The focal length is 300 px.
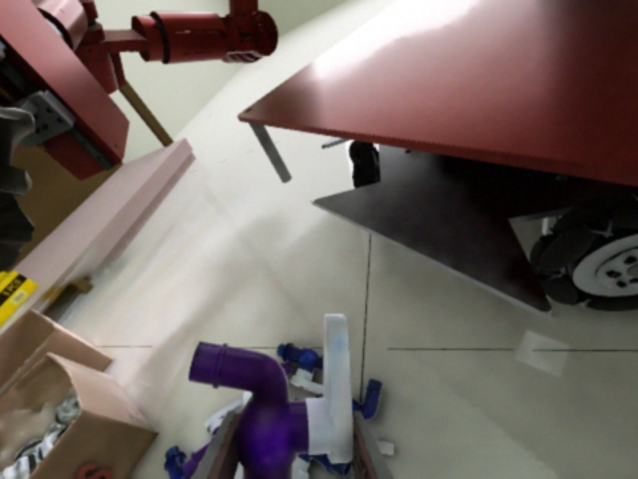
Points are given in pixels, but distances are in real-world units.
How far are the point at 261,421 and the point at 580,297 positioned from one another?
35.4cm

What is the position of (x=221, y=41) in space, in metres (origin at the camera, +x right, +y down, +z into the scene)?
(-0.143, -0.285, 0.419)

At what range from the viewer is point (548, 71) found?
20.8 centimetres

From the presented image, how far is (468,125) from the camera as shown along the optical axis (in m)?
0.200

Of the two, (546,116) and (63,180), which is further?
(63,180)

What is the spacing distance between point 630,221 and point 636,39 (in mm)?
126

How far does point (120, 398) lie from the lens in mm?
453

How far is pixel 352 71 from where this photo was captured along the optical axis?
0.378 metres

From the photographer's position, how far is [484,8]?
1.119 ft

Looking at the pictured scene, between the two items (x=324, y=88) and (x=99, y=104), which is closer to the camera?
(x=99, y=104)

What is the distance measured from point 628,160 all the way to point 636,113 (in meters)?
0.036

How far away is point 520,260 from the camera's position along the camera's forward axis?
27.1 centimetres

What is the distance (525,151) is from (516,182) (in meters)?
0.196

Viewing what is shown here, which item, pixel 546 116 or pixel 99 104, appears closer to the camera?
pixel 546 116

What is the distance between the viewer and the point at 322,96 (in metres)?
0.358

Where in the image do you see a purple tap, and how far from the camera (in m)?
[330,427], 0.125 m

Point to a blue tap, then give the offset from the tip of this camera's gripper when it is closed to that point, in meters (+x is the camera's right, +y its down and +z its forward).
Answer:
(305, 355), offset (-0.009, 0.065, 0.259)

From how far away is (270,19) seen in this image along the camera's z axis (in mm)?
483

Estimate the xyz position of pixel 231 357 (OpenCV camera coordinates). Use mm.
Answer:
(-38, 51, 125)
